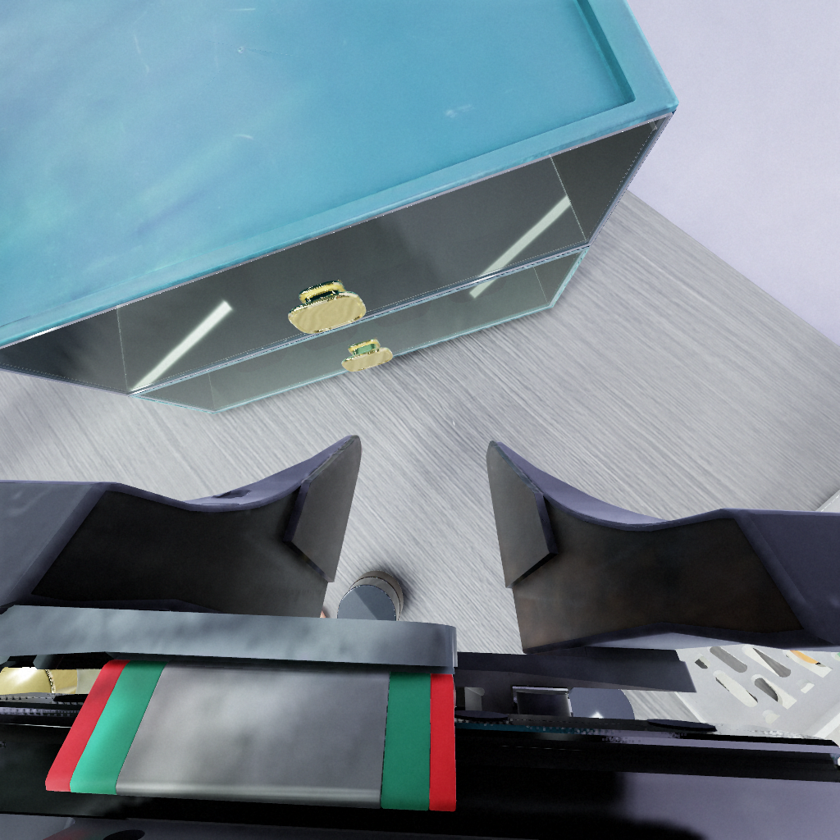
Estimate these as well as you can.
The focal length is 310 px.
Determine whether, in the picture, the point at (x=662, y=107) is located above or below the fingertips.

above

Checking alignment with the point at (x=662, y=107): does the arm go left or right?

right

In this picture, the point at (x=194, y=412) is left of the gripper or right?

left

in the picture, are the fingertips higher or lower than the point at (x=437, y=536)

higher

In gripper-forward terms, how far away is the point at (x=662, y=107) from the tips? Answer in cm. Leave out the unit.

9.0

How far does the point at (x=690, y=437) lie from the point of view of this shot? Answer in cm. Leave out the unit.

25.5

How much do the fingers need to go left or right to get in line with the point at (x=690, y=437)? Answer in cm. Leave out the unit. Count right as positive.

21.6

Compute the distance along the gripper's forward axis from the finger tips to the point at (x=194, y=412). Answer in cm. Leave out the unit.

10.5

